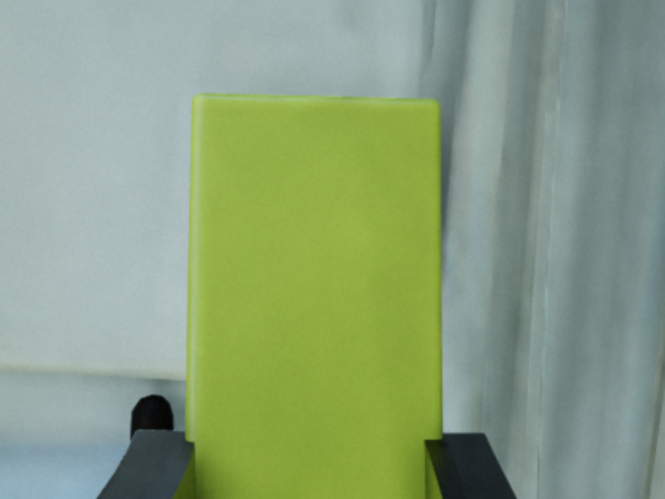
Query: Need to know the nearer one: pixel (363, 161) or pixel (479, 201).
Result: pixel (363, 161)
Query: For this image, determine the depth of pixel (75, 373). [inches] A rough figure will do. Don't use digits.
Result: seven inches
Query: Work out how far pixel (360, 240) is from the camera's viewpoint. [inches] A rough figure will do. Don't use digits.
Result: five inches
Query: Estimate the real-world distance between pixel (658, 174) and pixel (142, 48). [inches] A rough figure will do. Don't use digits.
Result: three inches
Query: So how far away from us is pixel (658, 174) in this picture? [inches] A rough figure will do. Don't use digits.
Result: five inches
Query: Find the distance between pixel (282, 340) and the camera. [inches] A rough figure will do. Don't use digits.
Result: four inches
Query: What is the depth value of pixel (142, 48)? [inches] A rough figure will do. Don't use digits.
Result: six inches
